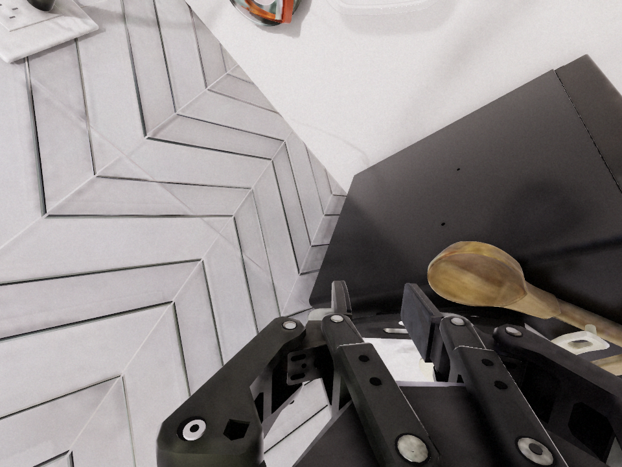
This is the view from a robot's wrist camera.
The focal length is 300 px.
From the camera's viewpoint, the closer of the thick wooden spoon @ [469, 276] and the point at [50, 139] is the thick wooden spoon @ [469, 276].
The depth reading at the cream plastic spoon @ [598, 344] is 225mm.
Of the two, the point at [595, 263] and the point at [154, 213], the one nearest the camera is the point at [595, 263].
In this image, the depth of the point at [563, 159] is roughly 283mm.
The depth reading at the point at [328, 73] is 505mm.
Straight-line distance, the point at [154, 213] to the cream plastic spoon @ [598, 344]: 447mm.
